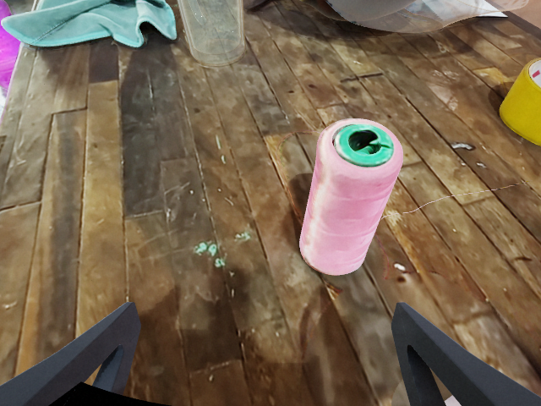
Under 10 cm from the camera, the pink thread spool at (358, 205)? no
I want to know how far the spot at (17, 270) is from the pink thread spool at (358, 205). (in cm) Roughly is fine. 26 cm
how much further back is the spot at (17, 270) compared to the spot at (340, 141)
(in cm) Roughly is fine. 9 cm
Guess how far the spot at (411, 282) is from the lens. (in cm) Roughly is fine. 24 cm
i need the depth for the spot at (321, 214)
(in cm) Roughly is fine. 19 cm
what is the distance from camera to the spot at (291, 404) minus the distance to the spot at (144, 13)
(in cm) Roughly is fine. -26 cm
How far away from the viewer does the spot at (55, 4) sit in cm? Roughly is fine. 51 cm
